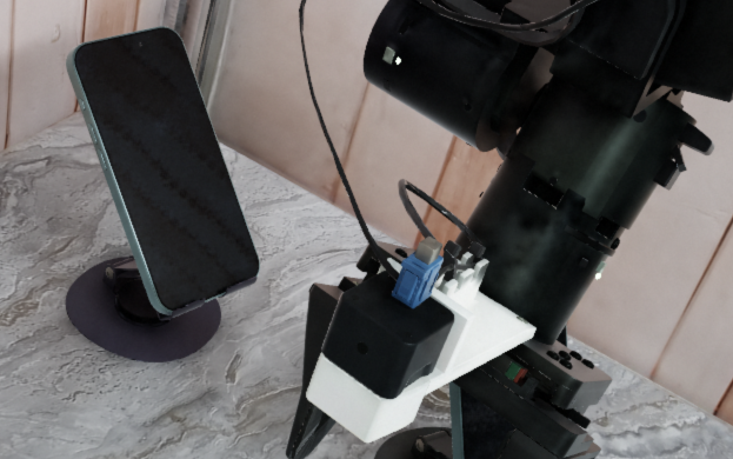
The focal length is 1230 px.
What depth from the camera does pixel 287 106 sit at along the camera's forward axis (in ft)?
2.938

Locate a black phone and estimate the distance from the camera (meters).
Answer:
[184,221], 0.653 meters

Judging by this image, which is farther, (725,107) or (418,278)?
(725,107)

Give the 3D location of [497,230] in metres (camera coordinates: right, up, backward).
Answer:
(0.050, 0.000, -0.474)

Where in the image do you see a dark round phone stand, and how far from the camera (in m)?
[98,303], 0.696 m

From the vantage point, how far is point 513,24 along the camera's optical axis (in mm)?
464

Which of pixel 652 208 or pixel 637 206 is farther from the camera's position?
pixel 652 208

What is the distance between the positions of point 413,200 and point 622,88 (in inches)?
18.05

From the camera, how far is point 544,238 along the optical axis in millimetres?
468

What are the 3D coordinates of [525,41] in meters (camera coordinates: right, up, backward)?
(0.058, 0.069, -0.452)

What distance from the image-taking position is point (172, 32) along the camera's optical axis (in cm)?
66.9

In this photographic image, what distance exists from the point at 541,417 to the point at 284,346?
0.279m

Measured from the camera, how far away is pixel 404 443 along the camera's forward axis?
673mm

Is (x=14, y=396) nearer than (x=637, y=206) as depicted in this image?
No

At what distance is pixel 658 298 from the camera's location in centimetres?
82.8

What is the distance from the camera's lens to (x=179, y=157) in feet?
2.158

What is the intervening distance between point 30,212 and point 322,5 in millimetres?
246

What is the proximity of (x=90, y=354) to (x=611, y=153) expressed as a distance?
329 mm

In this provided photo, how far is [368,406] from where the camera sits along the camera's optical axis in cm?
40.8
